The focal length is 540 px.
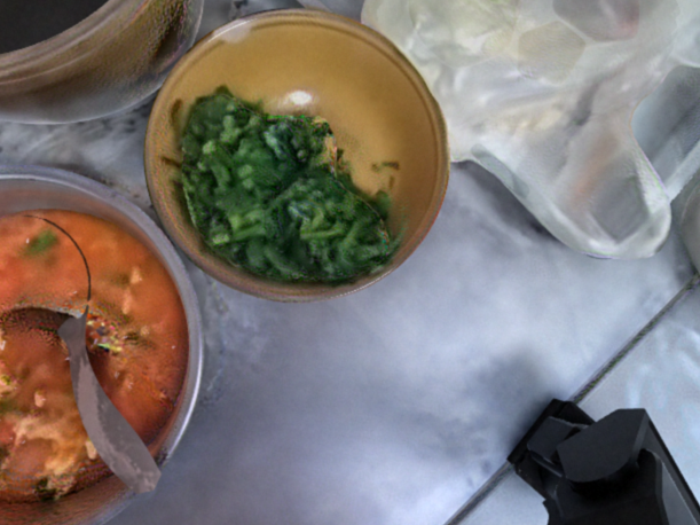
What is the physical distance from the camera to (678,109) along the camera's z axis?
436 millimetres

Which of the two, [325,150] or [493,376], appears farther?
[493,376]

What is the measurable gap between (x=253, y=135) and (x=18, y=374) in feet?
0.74

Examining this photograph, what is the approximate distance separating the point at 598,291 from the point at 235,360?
283 millimetres

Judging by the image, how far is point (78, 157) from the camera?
1.319 feet

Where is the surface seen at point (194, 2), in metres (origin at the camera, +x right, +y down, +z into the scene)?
(-0.095, -0.158, 0.328)

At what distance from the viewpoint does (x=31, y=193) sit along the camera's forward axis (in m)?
0.35

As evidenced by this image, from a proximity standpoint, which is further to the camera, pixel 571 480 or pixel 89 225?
pixel 89 225

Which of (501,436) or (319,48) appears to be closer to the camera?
(319,48)

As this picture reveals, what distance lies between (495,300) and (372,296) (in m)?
0.09

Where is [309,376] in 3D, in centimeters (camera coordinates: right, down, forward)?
(-3.0, 8.4, 39.6)

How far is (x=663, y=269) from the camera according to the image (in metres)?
0.42

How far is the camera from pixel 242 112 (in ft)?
1.22

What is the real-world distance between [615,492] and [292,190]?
0.25m

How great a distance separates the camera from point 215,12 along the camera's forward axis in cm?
42.1

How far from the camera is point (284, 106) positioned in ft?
1.30

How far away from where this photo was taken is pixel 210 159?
34.9 cm
